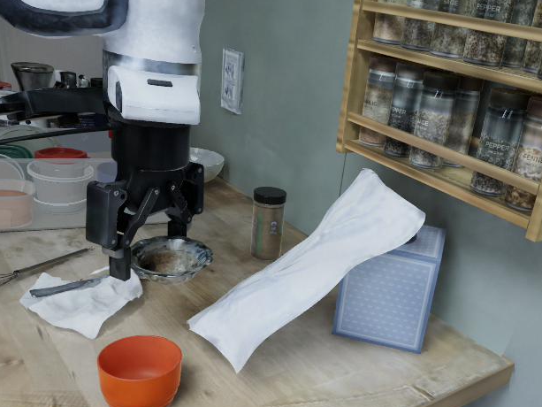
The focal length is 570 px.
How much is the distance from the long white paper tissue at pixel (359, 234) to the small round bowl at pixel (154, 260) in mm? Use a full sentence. The vector from the long white paper tissue at pixel (359, 234) to the small round bowl at pixel (154, 260) has a length of 229 millimetres.
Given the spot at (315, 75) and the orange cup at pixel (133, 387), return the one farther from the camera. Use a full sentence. Between the spot at (315, 75) and the orange cup at pixel (133, 387), the greater distance from the camera belongs to the spot at (315, 75).
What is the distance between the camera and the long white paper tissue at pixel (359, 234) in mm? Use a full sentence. The range from the camera to the long white paper tissue at pixel (359, 234) is 626 millimetres.
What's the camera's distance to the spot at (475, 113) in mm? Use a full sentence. The z-distance from the camera to the spot at (475, 113) is 651 millimetres.
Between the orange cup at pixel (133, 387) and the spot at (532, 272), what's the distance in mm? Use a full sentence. The distance separating the orange cup at pixel (133, 387) and the spot at (532, 272) is roughly 452 millimetres.
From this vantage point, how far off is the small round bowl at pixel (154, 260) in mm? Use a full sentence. From the lens, the small round bowl at pixel (154, 260) is about 659 millimetres away.
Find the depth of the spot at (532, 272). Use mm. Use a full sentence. Looking through the camera, the spot at (532, 272) is about 634 millimetres away.
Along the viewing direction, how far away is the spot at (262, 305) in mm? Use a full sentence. Seen from the camera, the spot at (262, 305) lies at a depth of 576 millimetres.
